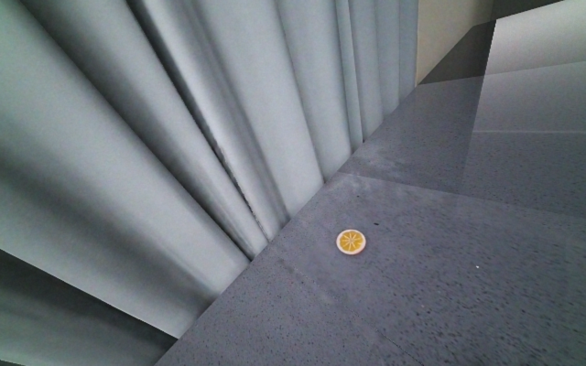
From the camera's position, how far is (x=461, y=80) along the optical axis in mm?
756

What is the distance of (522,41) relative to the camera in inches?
33.73

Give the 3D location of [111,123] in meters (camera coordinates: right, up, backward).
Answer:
(-0.215, 0.071, -0.221)

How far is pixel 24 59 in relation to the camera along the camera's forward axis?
0.574ft

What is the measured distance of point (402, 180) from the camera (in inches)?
17.51

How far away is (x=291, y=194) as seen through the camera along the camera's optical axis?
54.4cm

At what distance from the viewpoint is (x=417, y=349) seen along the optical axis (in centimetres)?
22.6

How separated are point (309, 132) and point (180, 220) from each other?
0.331 metres

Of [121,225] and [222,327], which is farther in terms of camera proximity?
[222,327]

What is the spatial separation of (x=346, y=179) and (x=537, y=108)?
1.685 ft

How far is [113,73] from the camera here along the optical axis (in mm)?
245

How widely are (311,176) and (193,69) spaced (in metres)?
0.351

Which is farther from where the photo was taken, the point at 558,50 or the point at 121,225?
the point at 558,50

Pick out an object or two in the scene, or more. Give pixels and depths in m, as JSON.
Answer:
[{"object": "orange slice", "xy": [355, 246], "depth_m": 0.351}]

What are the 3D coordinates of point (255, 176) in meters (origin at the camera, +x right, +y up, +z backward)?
(-0.078, 0.014, -0.385)

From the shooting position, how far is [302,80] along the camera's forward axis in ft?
1.603

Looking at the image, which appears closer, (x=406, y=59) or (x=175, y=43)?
(x=175, y=43)

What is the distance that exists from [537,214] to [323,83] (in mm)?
487
